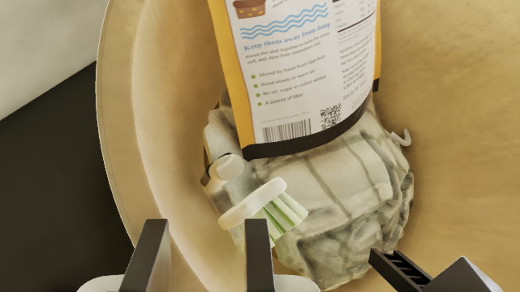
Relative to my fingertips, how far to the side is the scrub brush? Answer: Right 0.027m.
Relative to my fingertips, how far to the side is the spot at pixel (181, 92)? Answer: Left 0.028m.
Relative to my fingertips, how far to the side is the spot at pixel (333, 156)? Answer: Right 0.078m.
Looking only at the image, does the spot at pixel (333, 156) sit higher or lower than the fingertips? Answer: Higher.
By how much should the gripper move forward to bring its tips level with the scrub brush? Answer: 0.082m.
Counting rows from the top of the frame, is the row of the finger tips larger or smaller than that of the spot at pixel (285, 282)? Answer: Smaller.
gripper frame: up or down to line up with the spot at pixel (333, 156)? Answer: Down.
